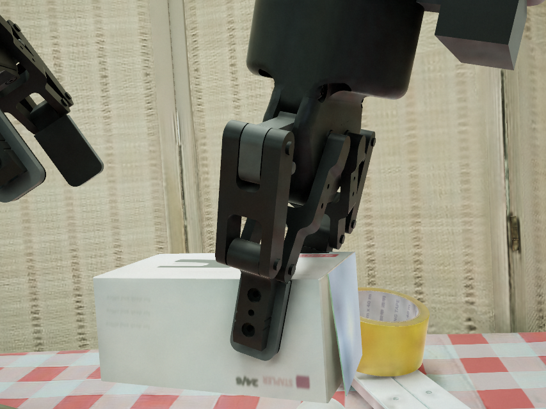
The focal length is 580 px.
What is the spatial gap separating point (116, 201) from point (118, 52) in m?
0.23

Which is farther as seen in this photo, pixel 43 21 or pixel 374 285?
pixel 43 21

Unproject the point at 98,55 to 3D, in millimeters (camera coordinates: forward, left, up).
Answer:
(870, 260, 222)

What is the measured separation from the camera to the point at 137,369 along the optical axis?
0.29 m

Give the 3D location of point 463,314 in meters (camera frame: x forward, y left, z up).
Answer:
(0.725, -0.242, -0.140)

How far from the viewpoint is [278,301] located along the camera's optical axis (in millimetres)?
250

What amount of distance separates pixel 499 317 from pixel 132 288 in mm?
560

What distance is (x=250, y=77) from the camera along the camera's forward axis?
2.720 feet

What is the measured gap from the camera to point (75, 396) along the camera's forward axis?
577mm

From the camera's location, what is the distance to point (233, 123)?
21.4 cm

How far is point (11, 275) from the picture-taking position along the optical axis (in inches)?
34.67

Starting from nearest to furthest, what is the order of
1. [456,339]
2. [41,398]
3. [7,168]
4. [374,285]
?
1. [7,168]
2. [41,398]
3. [456,339]
4. [374,285]

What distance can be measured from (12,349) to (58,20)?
0.50 meters

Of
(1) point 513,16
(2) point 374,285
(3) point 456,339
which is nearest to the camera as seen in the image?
(1) point 513,16

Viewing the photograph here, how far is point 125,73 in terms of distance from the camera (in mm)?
877

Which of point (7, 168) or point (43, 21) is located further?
point (43, 21)

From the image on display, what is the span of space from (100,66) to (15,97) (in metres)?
0.58

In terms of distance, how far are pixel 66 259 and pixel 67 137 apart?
1.969ft

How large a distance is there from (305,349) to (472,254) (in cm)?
51.3

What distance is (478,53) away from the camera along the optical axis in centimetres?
23.0

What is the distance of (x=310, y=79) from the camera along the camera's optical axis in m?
0.23

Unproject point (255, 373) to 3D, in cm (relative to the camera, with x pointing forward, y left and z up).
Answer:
(26.5, 0.8, -7.8)

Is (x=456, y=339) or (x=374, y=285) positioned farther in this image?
(x=374, y=285)
